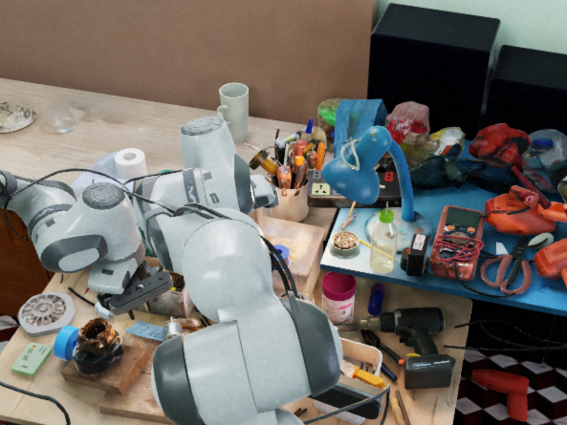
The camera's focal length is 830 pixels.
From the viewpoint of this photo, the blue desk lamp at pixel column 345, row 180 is 5.4 ft away.
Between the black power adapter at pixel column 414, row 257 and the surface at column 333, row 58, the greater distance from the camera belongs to the surface at column 333, row 58.
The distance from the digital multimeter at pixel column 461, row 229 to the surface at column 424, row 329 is 0.8 ft.
